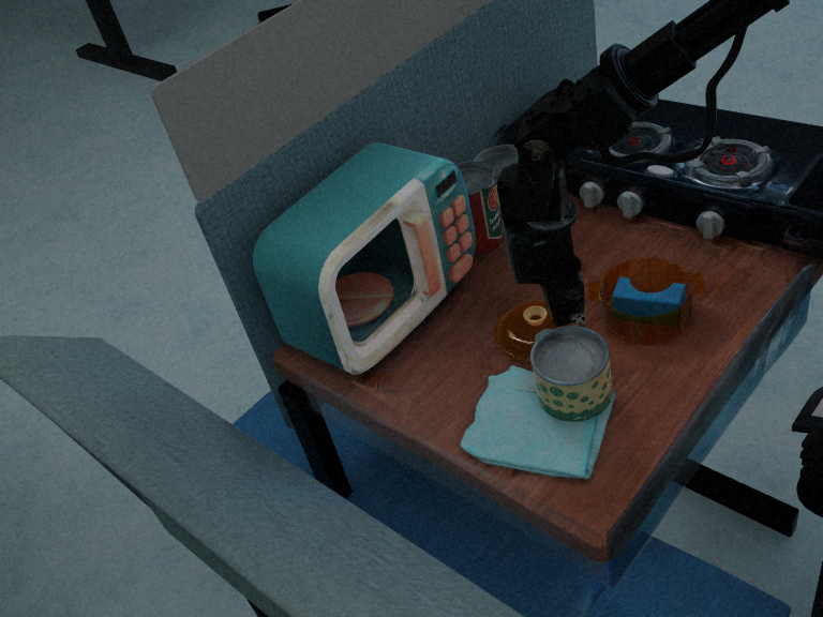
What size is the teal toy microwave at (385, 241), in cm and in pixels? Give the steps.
Actual span ≈ 24.1 cm
Edge pixels: (278, 331), (462, 177)
Apparent span = √((462 - 278)² + (331 - 177)²) = 240 px
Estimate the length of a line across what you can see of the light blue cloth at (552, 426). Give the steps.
Actual span ≈ 11.7 cm
Edge pixels: (476, 408), (602, 439)
Apparent span = √((602 - 476)² + (439 - 408)²) = 130 px
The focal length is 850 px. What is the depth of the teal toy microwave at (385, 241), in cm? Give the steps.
Depth = focal length · actual span / apparent span = 850 · 24.1 / 240 = 85.4 cm
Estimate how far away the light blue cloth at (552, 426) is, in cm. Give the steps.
Depth = focal length · actual span / apparent span = 850 · 11.7 / 130 = 76.5 cm
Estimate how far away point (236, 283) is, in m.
0.84
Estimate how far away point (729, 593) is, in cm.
82.4
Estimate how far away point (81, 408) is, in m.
0.73
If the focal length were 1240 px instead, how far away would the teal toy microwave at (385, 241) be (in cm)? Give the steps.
Depth = focal length · actual span / apparent span = 1240 · 24.1 / 240 = 124.5 cm
